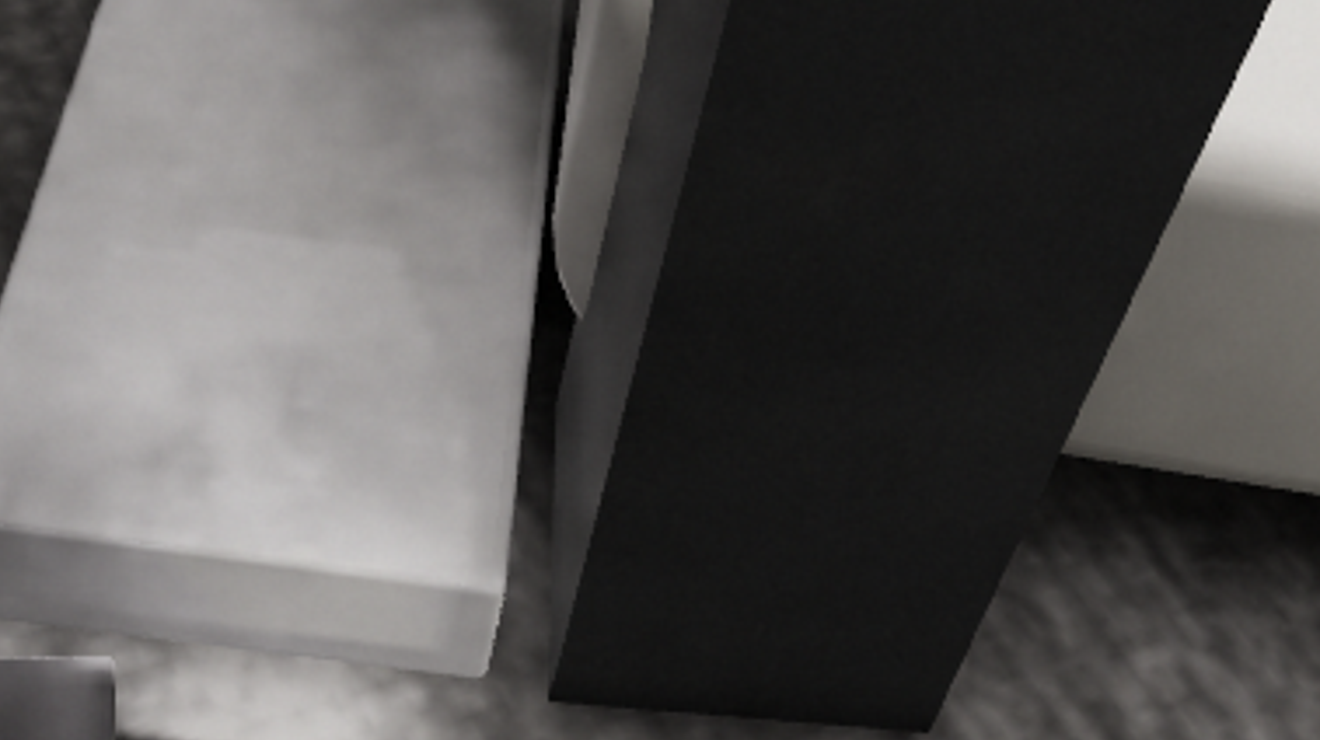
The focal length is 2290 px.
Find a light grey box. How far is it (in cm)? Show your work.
Location: (340, 298)
Endpoints: (28, 216), (537, 279)
Apparent size = √((537 - 28)² + (279 - 216)²) = 513 px
True size ≈ 18.9 cm
Depth = focal length · true size / apparent size = 2290 · 18.9 / 513 = 84.4 cm
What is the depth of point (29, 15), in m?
1.000
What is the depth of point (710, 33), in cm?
61.7
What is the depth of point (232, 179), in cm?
88.0
